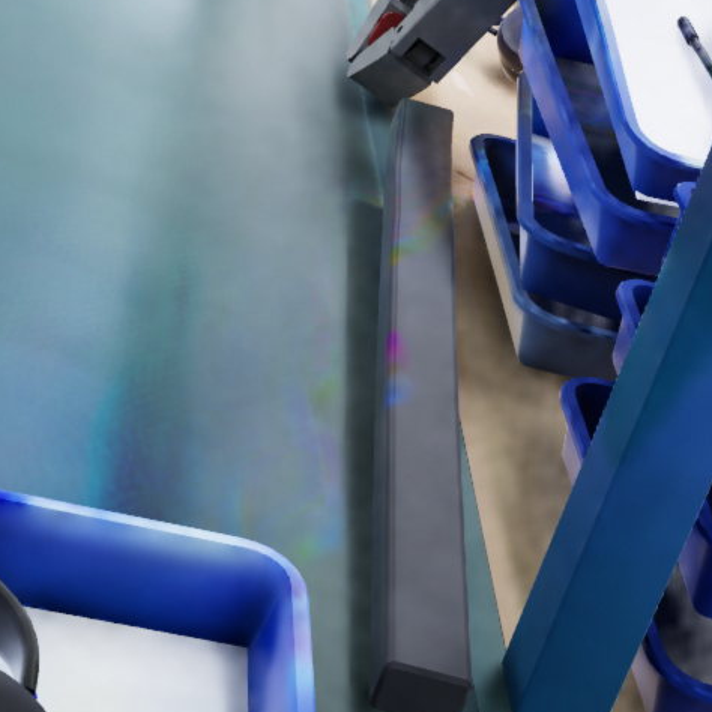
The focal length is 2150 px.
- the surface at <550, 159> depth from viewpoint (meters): 1.24
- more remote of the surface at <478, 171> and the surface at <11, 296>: surface at <478, 171>
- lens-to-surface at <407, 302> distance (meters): 1.04
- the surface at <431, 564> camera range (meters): 0.86
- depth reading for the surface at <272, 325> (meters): 1.05
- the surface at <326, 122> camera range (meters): 1.29
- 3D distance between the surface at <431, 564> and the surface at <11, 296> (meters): 0.26
